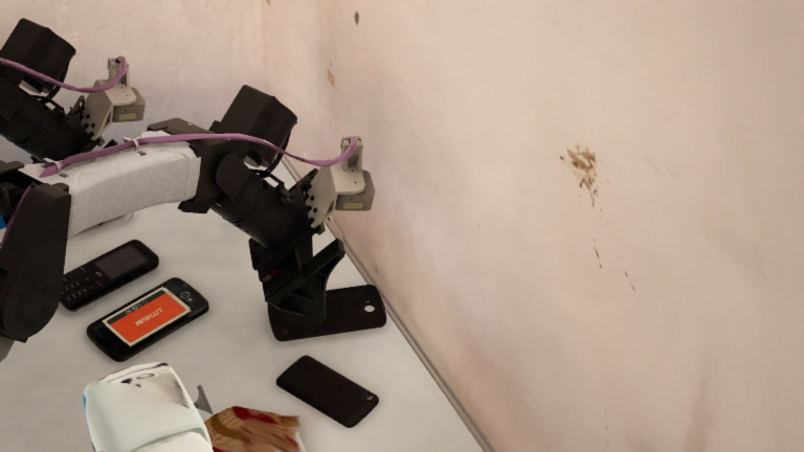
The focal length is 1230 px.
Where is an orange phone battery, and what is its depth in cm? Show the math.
Location: (129, 325)
Opposite edges: (115, 334), (178, 297)
Size in pixels = √((178 - 115)² + (334 - 297)²) = 73 px
True size ≈ 8.7 cm
Depth = focal length · true size / size in pixels = 1230 · 8.7 / 73 = 146.6 cm
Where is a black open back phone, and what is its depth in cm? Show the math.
Location: (184, 290)
Opposite edges: (98, 348), (195, 289)
Size in pixels = √((195 - 98)² + (348 - 289)²) = 114 px
True size ≈ 13.3 cm
Depth = focal length · true size / size in pixels = 1230 · 13.3 / 114 = 143.5 cm
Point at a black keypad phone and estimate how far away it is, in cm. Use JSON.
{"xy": [133, 255], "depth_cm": 146.8}
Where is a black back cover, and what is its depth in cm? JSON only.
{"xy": [312, 375], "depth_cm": 134.0}
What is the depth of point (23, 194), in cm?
100.6
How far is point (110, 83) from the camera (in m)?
1.380
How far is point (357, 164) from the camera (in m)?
1.288
